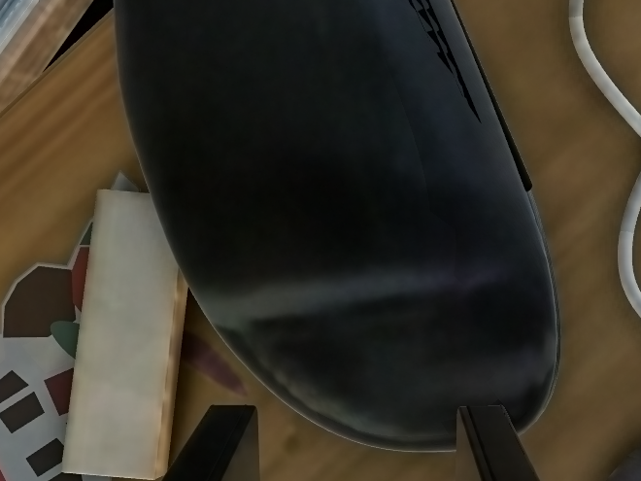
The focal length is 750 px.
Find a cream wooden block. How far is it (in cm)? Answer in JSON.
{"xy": [141, 406], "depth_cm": 19.6}
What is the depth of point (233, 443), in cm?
9.5
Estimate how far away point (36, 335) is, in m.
0.214
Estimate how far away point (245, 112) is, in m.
0.154
